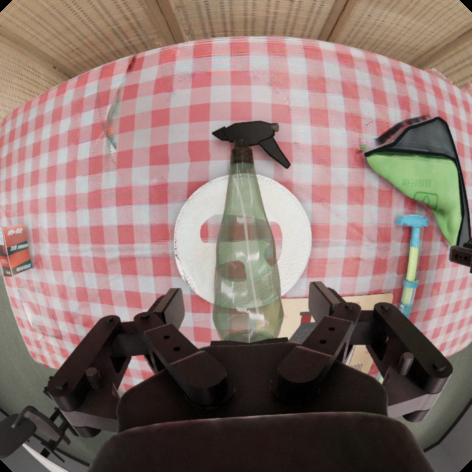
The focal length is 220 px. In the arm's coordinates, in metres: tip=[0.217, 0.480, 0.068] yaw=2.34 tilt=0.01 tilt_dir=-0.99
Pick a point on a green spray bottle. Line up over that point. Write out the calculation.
Green spray bottle: at (250, 284)
Spot straight below the gripper: (244, 258)
Offset right in the image ≈ 0.005 m
Offset up in the image ≈ -0.030 m
Image right, in the arm's axes = (cos(yaw), sin(yaw)) = (cos(2.34), sin(2.34)) = (-0.696, 0.718)
Image up, in the arm's axes = (-sin(yaw), cos(yaw)) = (-0.718, -0.696)
Move = offset right × image right + offset up × image up = 0.005 × (-0.696, 0.718) + (-0.030) × (-0.718, -0.696) = (0.018, 0.024) m
Goal = tip + move = (0.217, 0.480) + (0.018, 0.024) = (0.235, 0.504) m
Length of the move = √(0.018² + 0.024²) = 0.030 m
Already lined up (within 0.02 m)? 0.030 ≥ 0.02, so no
